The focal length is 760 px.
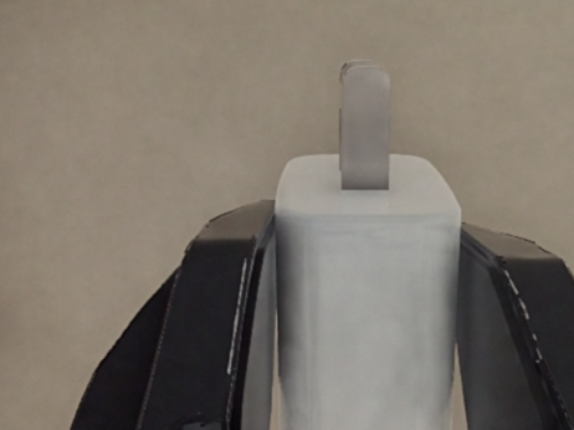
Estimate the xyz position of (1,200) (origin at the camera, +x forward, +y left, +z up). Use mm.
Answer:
(179, 66, 3)

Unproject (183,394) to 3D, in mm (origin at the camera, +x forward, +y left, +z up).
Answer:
(62, 8, -15)

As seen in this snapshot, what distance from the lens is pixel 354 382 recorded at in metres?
0.092

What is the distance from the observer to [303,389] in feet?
0.306

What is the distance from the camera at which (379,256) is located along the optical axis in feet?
0.288

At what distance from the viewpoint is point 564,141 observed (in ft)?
0.521

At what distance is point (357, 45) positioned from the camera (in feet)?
0.539

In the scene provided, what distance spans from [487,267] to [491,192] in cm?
8.6

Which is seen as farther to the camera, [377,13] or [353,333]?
[377,13]

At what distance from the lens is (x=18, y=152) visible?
0.583ft

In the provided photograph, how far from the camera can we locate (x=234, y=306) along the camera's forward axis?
0.235ft

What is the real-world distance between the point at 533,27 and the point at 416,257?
9.2cm

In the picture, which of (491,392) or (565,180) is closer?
(491,392)

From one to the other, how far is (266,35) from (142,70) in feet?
0.096

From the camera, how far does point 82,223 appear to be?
17.6cm

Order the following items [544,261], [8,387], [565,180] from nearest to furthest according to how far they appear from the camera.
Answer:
1. [544,261]
2. [565,180]
3. [8,387]
